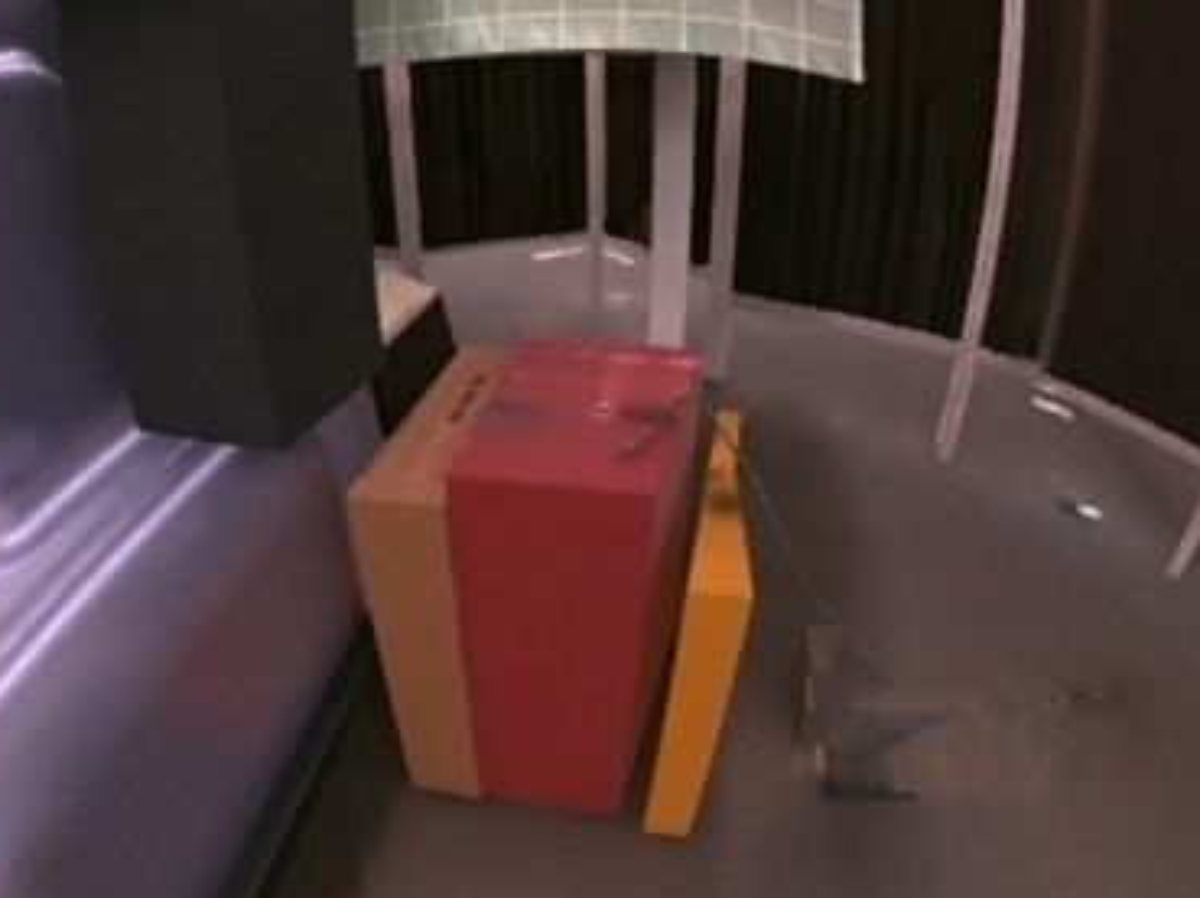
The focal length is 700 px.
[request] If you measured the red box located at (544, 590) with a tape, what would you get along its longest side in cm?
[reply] Approx. 43.0 cm
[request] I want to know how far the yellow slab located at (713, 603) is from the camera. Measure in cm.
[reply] Approx. 43.5 cm
